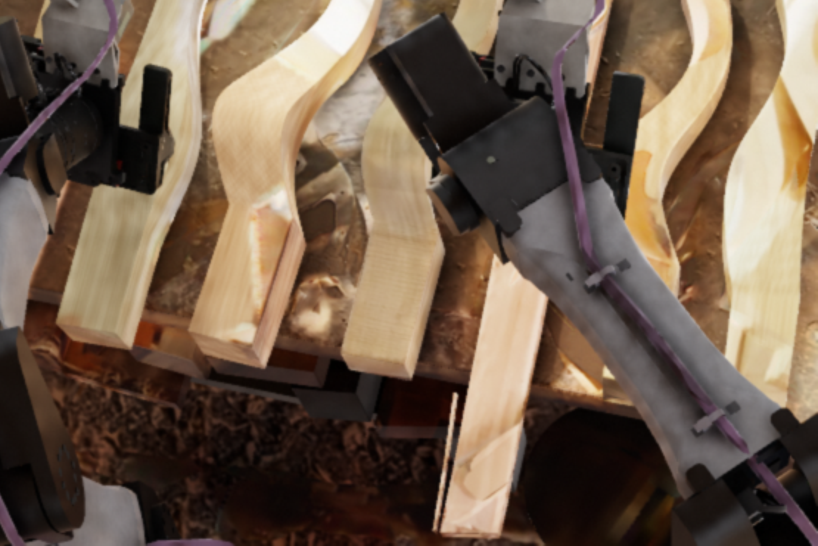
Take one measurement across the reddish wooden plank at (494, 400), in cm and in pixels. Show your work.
Real size ≈ 4.8 cm
Edge pixels: (467, 395), (526, 406)
Size in pixels = √((526 - 467)² + (406 - 395)²) = 60 px
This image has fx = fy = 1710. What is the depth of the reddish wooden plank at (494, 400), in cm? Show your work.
Distance from the camera = focal length × real size / size in pixels = 1710 × 4.8 / 60 = 136.8 cm
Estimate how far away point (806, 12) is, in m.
1.42
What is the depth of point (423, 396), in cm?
158.6
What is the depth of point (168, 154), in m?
1.40
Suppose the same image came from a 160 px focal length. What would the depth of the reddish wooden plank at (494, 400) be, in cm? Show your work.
Distance from the camera = focal length × real size / size in pixels = 160 × 4.8 / 60 = 12.8 cm
